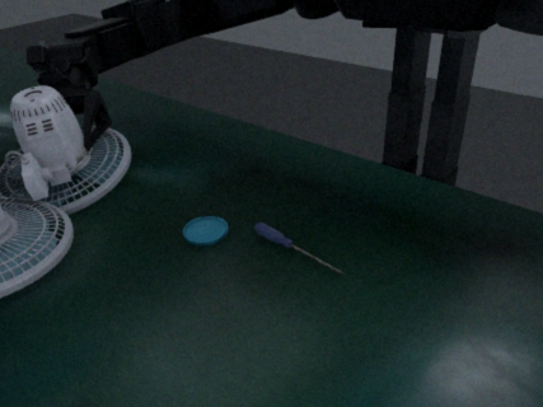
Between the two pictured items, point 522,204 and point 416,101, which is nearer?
point 416,101

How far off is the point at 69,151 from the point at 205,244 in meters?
0.243

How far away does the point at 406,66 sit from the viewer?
3.124 ft

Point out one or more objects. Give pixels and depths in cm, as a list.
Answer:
- purple handled screwdriver [288, 243]: 58.0 cm
- blue round cap [215, 227]: 63.0 cm
- white desk fan [34, 131]: 62.7 cm

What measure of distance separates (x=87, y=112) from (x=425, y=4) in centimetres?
54.4

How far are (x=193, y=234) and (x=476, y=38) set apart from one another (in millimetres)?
653

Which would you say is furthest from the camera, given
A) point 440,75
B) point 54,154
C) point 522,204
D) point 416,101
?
point 522,204

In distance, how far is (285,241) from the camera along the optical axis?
0.583 m

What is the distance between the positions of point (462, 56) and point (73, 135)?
681 millimetres

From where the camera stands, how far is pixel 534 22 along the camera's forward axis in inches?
26.78

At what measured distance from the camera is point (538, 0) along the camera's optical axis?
636 millimetres

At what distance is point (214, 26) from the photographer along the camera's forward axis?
38.55 inches

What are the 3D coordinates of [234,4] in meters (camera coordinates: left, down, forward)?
(0.073, -0.390, 0.930)

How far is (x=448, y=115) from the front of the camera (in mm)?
936

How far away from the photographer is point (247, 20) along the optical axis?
95.5cm

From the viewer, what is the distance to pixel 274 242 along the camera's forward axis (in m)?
0.596

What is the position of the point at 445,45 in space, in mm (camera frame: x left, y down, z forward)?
(-318, -290, 883)

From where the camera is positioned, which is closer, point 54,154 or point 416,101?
point 54,154
